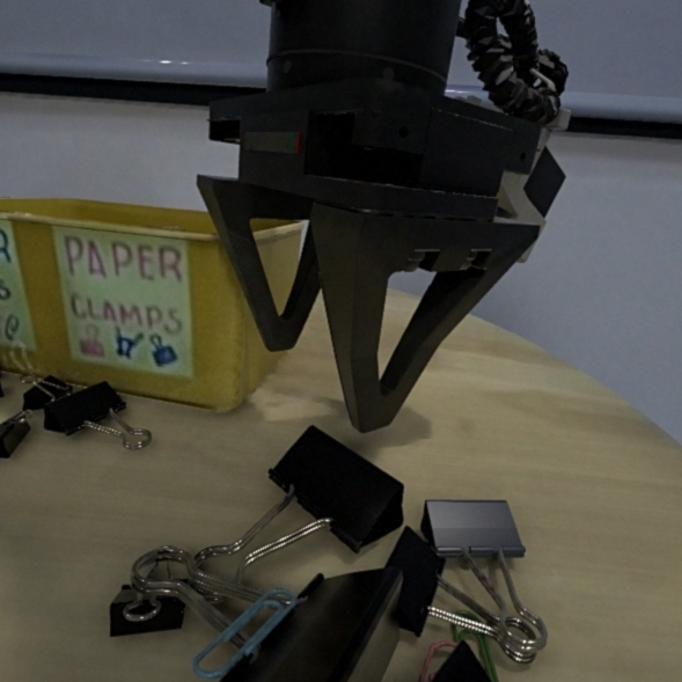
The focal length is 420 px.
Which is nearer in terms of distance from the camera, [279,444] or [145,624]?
[145,624]

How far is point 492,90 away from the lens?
0.417 feet

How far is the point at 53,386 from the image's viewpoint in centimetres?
23.4

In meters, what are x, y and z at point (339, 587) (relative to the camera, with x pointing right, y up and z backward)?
(0.000, -0.070, -0.126)

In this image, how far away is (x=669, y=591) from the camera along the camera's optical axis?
0.16 meters

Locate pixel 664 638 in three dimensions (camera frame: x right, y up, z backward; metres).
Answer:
(0.100, -0.091, -0.140)

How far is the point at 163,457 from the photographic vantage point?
0.20m

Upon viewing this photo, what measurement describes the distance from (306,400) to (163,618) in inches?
5.77

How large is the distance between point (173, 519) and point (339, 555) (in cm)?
6.5

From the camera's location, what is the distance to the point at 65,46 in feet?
1.80

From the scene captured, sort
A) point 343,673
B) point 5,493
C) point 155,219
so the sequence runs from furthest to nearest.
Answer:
point 155,219 > point 5,493 > point 343,673

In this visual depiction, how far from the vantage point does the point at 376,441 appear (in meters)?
0.23

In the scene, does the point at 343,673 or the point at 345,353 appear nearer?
the point at 343,673

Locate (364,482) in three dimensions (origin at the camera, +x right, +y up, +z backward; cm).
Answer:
(0.9, -5.4, -16.7)

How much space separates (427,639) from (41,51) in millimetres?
782

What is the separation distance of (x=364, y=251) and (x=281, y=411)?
6.72 inches

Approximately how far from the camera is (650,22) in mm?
482

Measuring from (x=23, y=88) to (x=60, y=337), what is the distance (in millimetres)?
582

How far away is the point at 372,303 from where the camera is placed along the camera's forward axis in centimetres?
10.6

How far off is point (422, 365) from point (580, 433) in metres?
0.17

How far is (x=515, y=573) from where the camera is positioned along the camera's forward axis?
0.16 m

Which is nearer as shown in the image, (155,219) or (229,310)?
(229,310)

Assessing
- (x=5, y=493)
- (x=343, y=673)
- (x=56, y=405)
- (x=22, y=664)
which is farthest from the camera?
(x=56, y=405)
